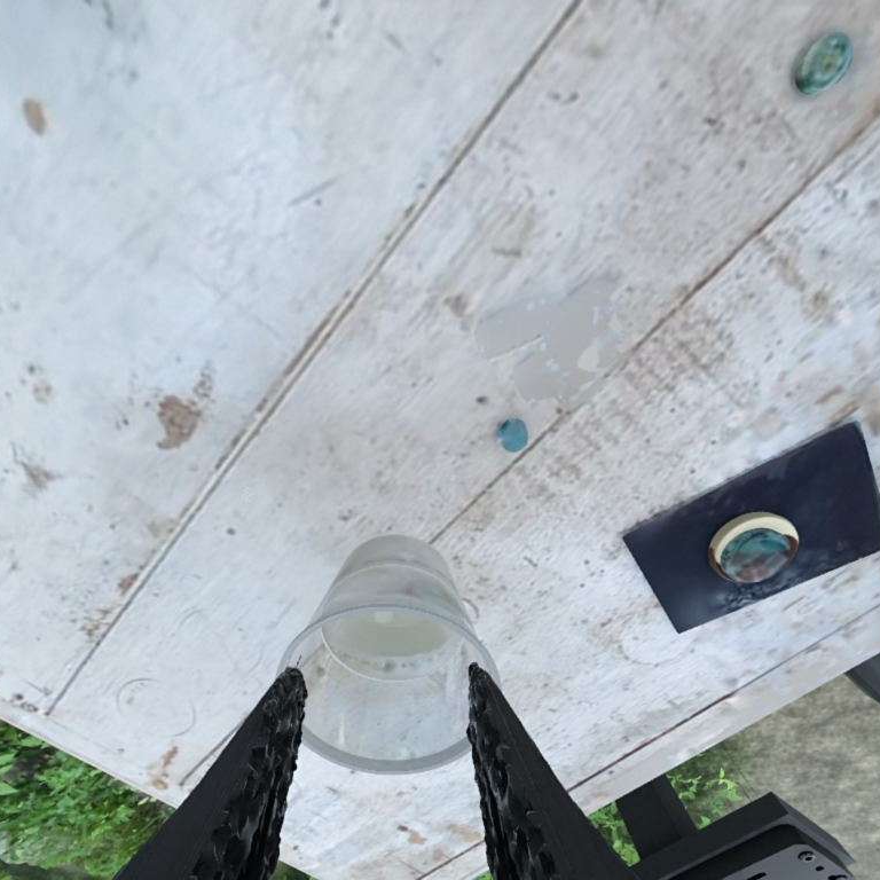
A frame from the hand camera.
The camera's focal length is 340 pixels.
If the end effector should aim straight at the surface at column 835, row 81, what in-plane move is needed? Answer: 6.3 inches right; 6.6 inches up.
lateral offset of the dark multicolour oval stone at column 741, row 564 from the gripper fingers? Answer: 6.9 inches right.
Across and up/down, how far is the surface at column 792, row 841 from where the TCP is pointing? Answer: 10.6 inches right; 9.5 inches down.
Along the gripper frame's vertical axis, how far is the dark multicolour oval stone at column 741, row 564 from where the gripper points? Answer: 1.0 inches down.
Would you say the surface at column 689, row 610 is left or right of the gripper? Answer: Right.
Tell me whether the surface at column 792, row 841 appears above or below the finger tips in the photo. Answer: Below.
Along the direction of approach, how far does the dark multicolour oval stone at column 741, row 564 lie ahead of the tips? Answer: Approximately 3.0 inches.
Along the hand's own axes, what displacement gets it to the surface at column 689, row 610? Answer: 6.6 inches right; 2.6 inches down; 3.3 inches forward.
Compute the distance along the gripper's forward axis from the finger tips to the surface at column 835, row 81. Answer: Approximately 3.9 inches.
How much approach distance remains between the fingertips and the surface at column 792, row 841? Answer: Approximately 2.2 inches.
